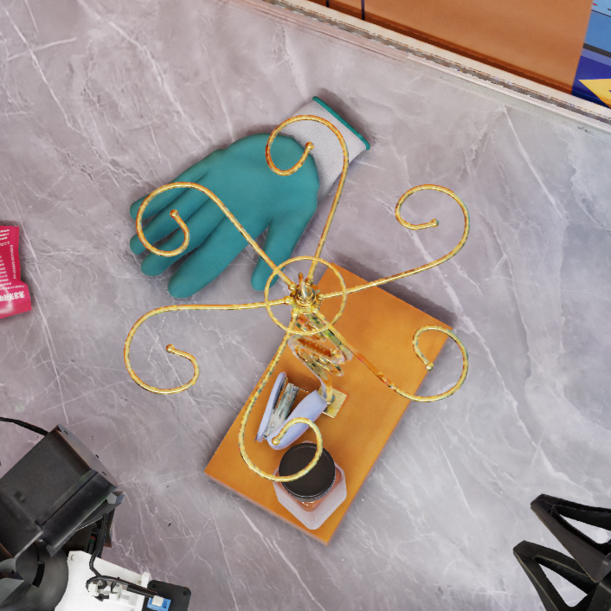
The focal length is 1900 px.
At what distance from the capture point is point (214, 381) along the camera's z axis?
1.62m

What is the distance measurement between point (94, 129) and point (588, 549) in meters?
0.67

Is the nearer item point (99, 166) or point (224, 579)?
point (224, 579)

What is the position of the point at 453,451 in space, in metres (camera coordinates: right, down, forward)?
(0.124, 0.122, 1.594)

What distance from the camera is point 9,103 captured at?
1701mm

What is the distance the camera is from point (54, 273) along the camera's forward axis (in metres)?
1.65

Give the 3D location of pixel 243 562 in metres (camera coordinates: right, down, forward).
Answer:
(-0.051, 0.213, 1.576)

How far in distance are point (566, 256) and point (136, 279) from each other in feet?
1.22

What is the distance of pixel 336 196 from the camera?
1314 millimetres

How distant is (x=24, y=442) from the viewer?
5.291 feet

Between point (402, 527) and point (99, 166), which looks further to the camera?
point (99, 166)

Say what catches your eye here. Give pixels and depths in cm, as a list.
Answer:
- wine glass rack (387,343): 160.2 cm

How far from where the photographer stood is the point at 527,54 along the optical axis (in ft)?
5.50

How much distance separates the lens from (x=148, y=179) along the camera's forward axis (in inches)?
65.90

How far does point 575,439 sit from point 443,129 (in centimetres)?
30.0

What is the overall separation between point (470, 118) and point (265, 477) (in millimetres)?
532

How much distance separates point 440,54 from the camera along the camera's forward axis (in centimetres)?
171.4
